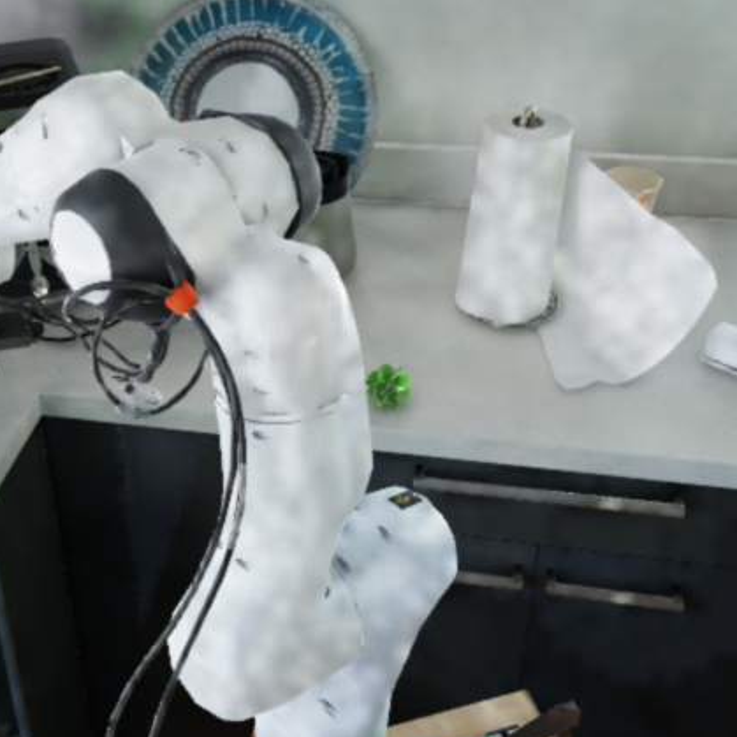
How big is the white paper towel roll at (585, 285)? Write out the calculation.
Real span: about 34.0 cm
Endpoints: (475, 175), (660, 360)
Span in pixels = sqrt((660 - 475)^2 + (360 - 175)^2) = 262 px
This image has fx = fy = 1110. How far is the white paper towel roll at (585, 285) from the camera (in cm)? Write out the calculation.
Distance from the camera = focal length * real span / span in pixels = 1110 * 34.0 / 262 = 144.0 cm
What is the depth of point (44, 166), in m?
0.857
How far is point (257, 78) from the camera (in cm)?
184.1
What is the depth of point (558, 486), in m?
1.419
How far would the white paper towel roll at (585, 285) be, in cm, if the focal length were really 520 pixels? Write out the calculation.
Distance from the camera = focal length * real span / span in pixels = 520 * 34.0 / 262 = 67.5 cm
